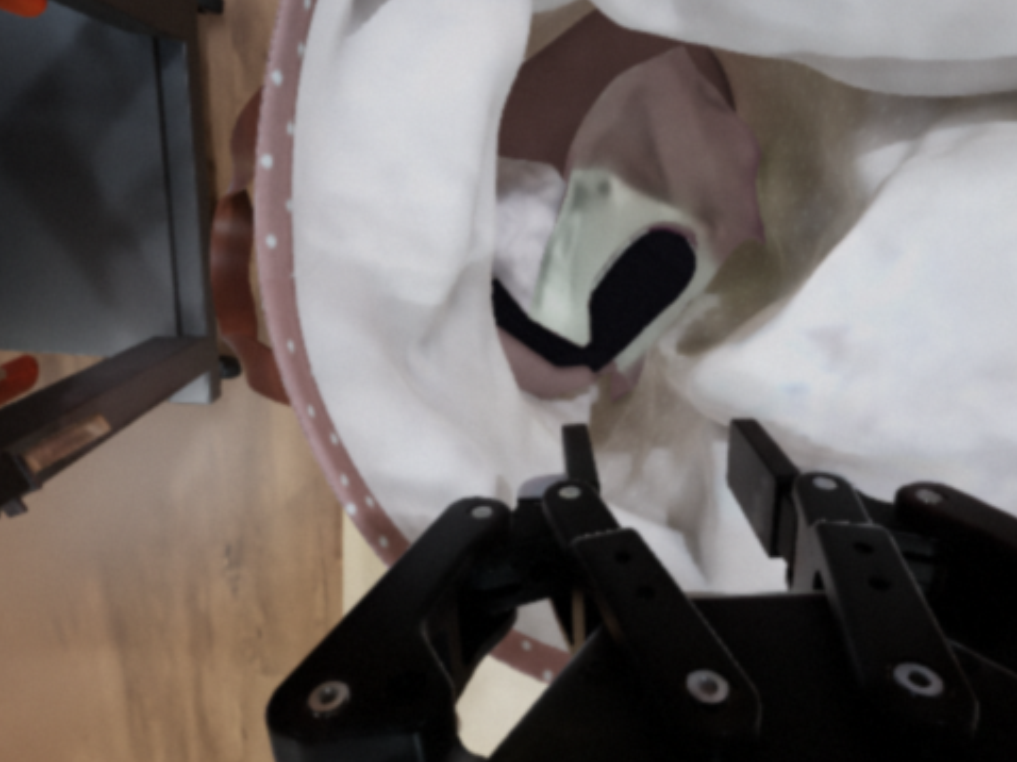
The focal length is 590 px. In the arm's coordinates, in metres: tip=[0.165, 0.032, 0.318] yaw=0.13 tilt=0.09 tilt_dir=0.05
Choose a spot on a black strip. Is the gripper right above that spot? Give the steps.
Black strip: pixel (645, 294)
Spot straight below the gripper: (545, 274)
Offset right in the picture ≈ 0.090 m
Offset up in the picture ≈ -0.024 m
Picture right, in the arm's axes = (cos(yaw), sin(yaw)) = (cos(0.13), sin(0.13)) = (0.992, 0.130)
Picture up, in the arm's axes = (-sin(yaw), cos(yaw)) = (-0.130, 0.992)
Move = offset right * picture right + offset up * picture up = 0.090 * (0.992, 0.130) + (-0.024) * (-0.130, 0.992) = (0.092, -0.012) m
Target = tip + move = (0.165, 0.032) + (0.092, -0.012) = (0.257, 0.020) m
Length of the move = sqrt(0.092^2 + (-0.012)^2) = 0.093 m
Lined up (within 0.02 m)? 0.093 >= 0.02, so no
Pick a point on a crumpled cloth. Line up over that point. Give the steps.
Crumpled cloth: pixel (707, 196)
Spot straight below the gripper: (545, 274)
Offset right in the picture ≈ 0.137 m
Offset up in the picture ≈ 0.059 m
Picture right, in the arm's axes = (cos(yaw), sin(yaw)) = (cos(0.13), sin(0.13)) = (0.992, 0.130)
Picture up, in the arm's axes = (-sin(yaw), cos(yaw)) = (-0.130, 0.992)
Move = offset right * picture right + offset up * picture up = 0.137 * (0.992, 0.130) + 0.059 * (-0.130, 0.992) = (0.128, 0.076) m
Target = tip + move = (0.165, 0.032) + (0.128, 0.076) = (0.293, 0.108) m
Length of the move = sqrt(0.128^2 + 0.076^2) = 0.149 m
Lined up before the move (within 0.02 m)? 0.149 >= 0.02, so no
